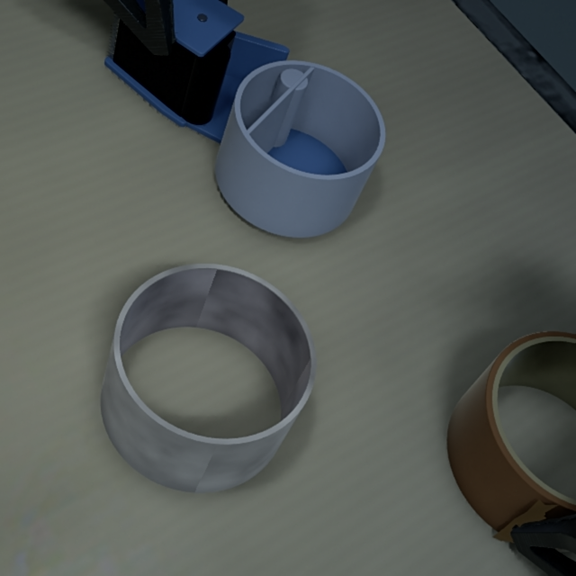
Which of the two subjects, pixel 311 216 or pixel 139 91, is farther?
pixel 139 91

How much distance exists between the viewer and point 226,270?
0.422 metres

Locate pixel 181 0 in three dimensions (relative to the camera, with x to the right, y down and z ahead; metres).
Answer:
(-0.051, -0.139, 0.494)

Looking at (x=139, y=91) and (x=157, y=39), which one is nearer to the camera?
(x=157, y=39)

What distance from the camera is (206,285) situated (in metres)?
0.431

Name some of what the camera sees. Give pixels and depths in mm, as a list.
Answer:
- empty tape core (271,332): 440 mm
- brown tape roll (482,481): 432 mm
- blue tape dispenser (263,123): 475 mm

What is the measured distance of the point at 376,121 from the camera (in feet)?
1.611

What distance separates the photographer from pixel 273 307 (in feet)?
1.407

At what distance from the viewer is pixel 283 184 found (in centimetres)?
46.4

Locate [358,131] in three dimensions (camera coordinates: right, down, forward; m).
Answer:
(0.035, -0.078, 0.509)

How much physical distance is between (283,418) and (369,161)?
0.410ft

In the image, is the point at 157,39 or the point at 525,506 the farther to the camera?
the point at 157,39

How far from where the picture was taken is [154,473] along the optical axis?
409 mm

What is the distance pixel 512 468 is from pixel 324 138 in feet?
0.671

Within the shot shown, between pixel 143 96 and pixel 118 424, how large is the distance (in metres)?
0.192

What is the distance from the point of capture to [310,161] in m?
0.525

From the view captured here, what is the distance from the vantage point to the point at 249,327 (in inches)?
17.66

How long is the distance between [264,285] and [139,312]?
2.07 inches
